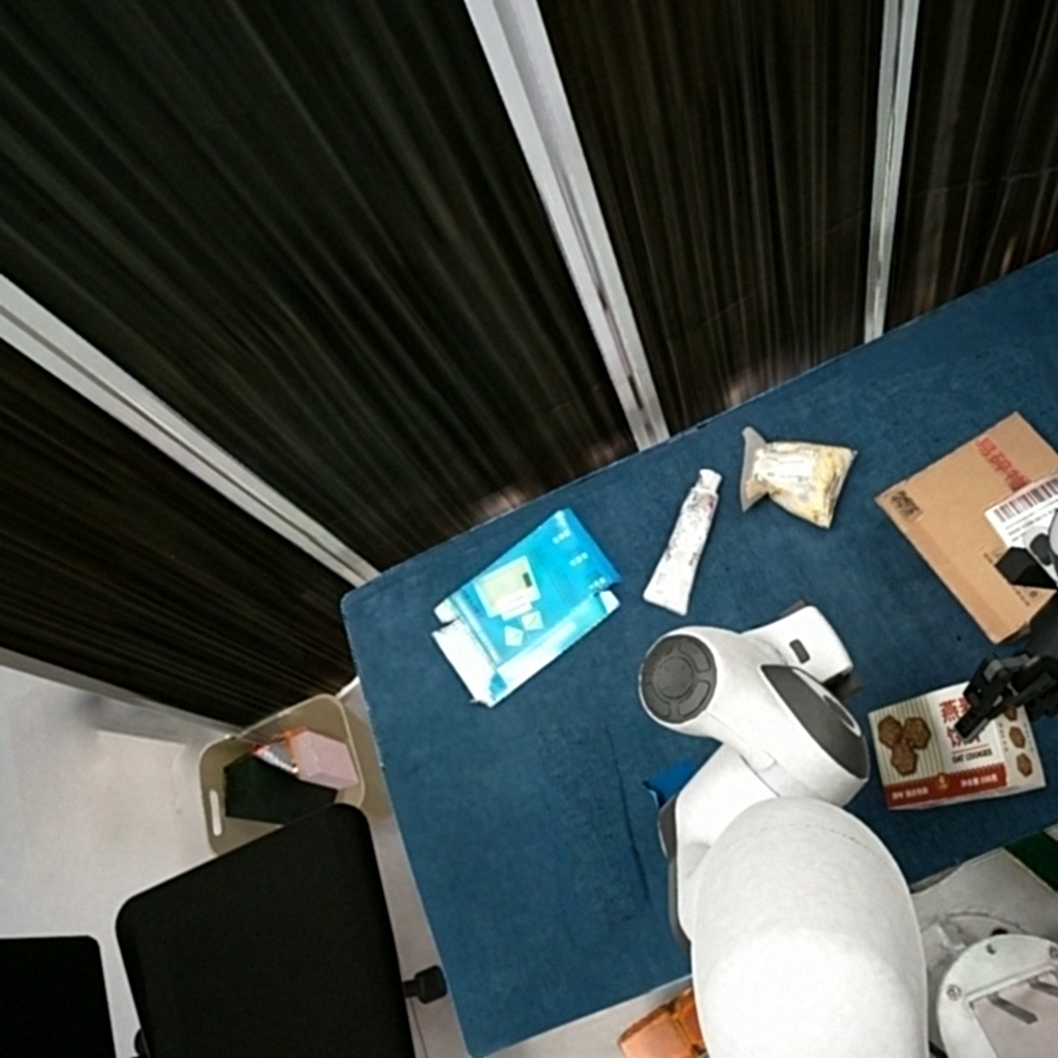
Query: The snack bag near (797, 469) or the cookie box near (915, 776), which one's closer? Answer in a sentence.
Result: The cookie box is nearer the lens.
Query: I want to know how far the white squeeze tube near (665, 580) is from the camera. Tell me briefly.
Result: Roughly 46.6 inches from the viewpoint.
Query: Longest side of the blue flattened carton near (494, 648) — how long? Tell me briefly.
Result: Approximately 9.4 inches.
